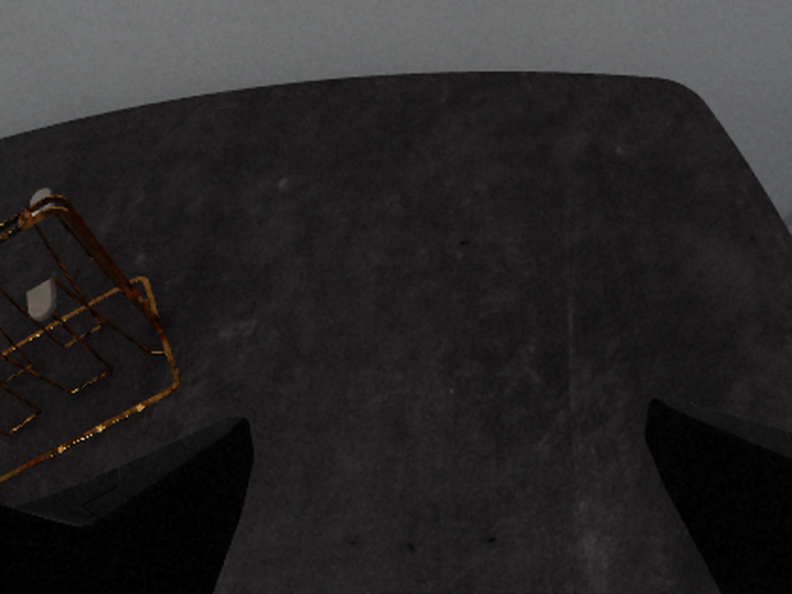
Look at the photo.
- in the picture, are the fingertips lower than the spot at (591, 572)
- No.
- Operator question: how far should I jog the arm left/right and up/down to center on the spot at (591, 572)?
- Needs 4.6 in right and 8.0 in down to point at the spot at (591, 572).
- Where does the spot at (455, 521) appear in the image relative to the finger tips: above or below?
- In the image, the spot at (455, 521) is below the finger tips.
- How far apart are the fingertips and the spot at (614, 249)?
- Around 15.8 in, I'd say.
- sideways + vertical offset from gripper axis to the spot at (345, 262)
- Aligning the claw with the spot at (345, 262) in the tool frame takes 2.4 in left and 1.1 in down.
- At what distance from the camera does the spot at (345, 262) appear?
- It's roughly 18.0 in from the lens.
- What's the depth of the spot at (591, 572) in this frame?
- Roughly 11.9 in.
